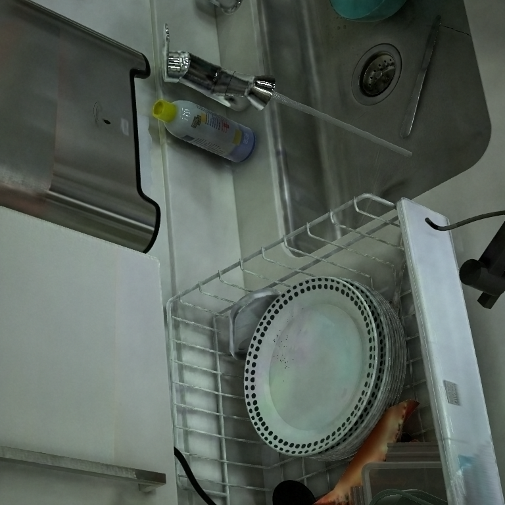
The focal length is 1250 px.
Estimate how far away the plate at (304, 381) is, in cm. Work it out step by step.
Real size ≈ 26.3 cm
Edge pixels: (288, 454), (333, 277)
Apparent size = sqrt((333 - 288)^2 + (454 - 277)^2) = 183 px
Depth = focal length * real size / apparent size = 1250 * 26.3 / 183 = 179.6 cm
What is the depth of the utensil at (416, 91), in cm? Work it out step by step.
Real size ≈ 22.2 cm
Edge pixels: (403, 138), (438, 15)
Apparent size = sqrt((438 - 403)^2 + (138 - 15)^2) = 128 px
Depth = focal length * real size / apparent size = 1250 * 22.2 / 128 = 216.8 cm
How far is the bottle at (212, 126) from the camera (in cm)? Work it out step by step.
Real size ≈ 6.4 cm
Edge pixels: (203, 148), (218, 113)
Apparent size = sqrt((218 - 203)^2 + (148 - 113)^2) = 38 px
Depth = focal length * real size / apparent size = 1250 * 6.4 / 38 = 210.5 cm
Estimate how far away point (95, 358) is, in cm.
136.2
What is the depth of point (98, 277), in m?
1.414
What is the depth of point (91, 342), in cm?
136.6
